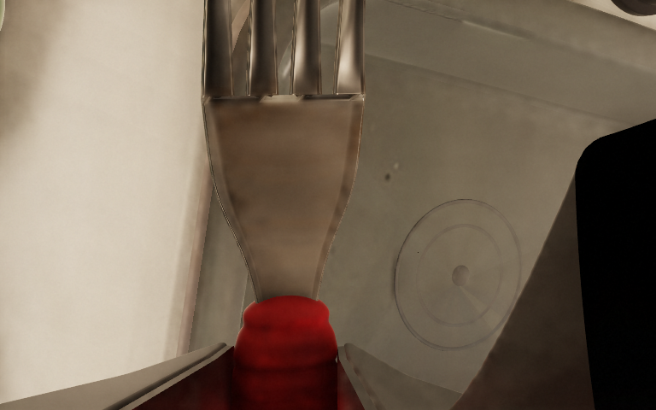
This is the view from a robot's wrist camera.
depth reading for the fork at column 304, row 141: 11.6 cm.
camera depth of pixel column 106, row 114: 16.5 cm.
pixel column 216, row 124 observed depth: 11.4 cm.
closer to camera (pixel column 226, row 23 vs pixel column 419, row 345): Pixel column 226, row 23.
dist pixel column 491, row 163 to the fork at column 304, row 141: 18.5 cm.
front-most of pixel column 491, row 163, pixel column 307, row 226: Pixel column 307, row 226.
